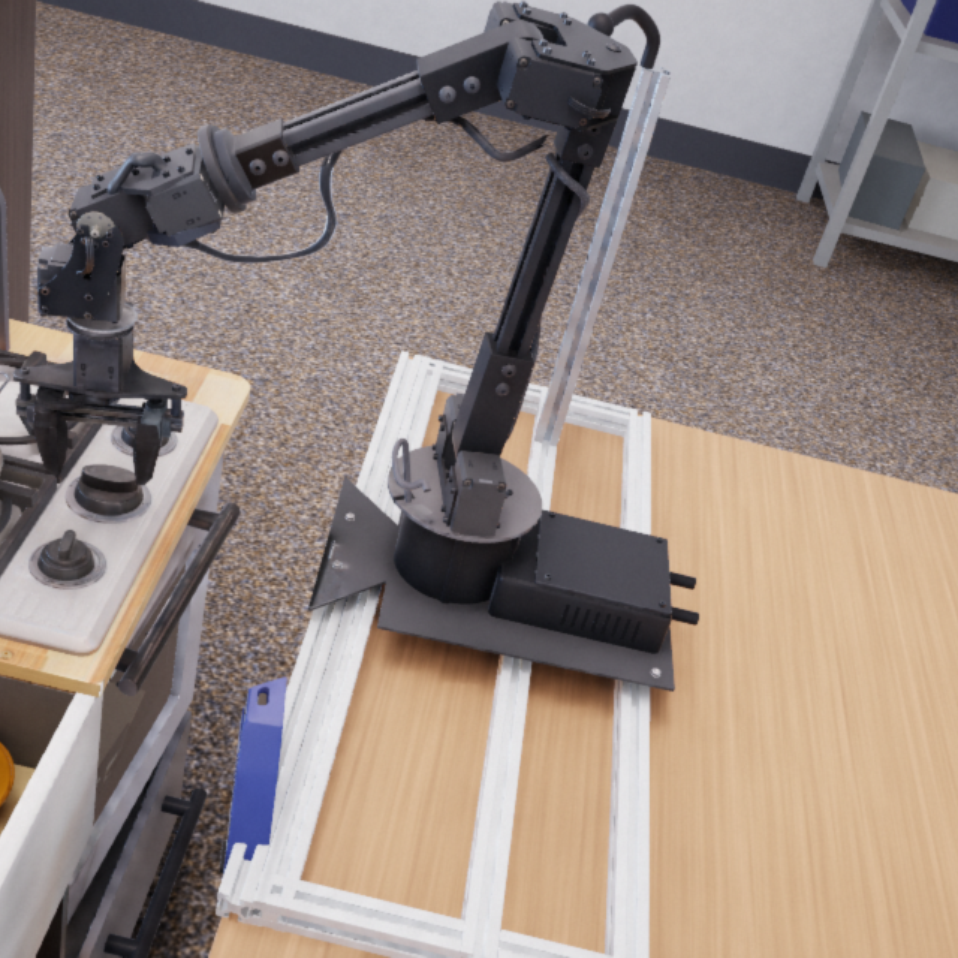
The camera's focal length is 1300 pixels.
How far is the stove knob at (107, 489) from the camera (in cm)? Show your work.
Physical size ≈ 4.5 cm
Edge pixels: (75, 489), (141, 489)
Size in the image = 141 - 75 = 66 px
Distance from the camera = focal length × physical size / size in the image = 1300 × 4.5 / 66 = 88.6 cm
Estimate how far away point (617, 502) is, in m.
1.08
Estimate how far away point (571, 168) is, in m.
0.73
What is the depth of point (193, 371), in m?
1.10
